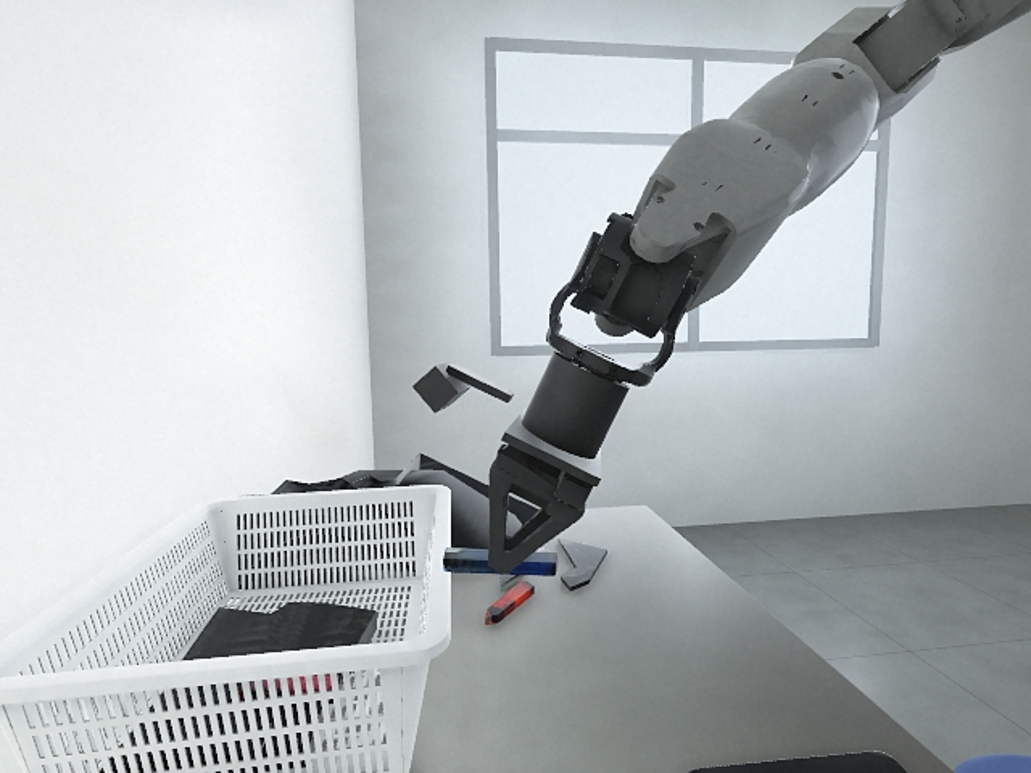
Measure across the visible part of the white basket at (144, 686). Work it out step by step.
Real span ≈ 31.1 cm
Edge pixels: (18, 628), (450, 628)
Span in the image = 450 - 18 = 432 px
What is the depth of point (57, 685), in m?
0.339
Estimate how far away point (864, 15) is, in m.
0.543
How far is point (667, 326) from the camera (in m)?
0.366
